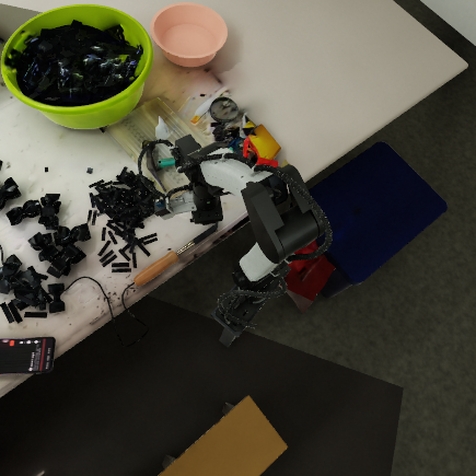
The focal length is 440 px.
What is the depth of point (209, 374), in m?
1.593
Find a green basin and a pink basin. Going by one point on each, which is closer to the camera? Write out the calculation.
Green basin: at (115, 104), depth ≈ 104.3 cm
Pink basin: at (184, 43), depth ≈ 133.5 cm
Comparison: 104.3 < 133.5
Answer: green basin
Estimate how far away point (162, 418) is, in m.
1.513
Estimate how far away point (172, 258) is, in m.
1.011
